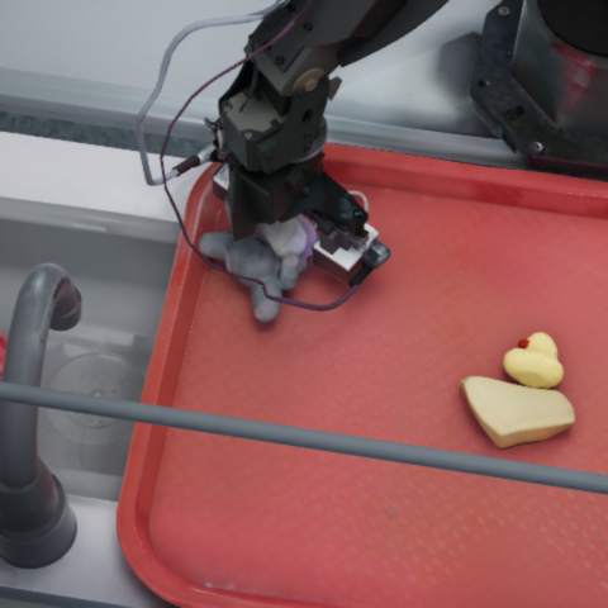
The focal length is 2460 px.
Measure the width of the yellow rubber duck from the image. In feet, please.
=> 0.1 ft
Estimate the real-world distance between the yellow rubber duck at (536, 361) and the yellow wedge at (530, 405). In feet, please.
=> 0.1 ft
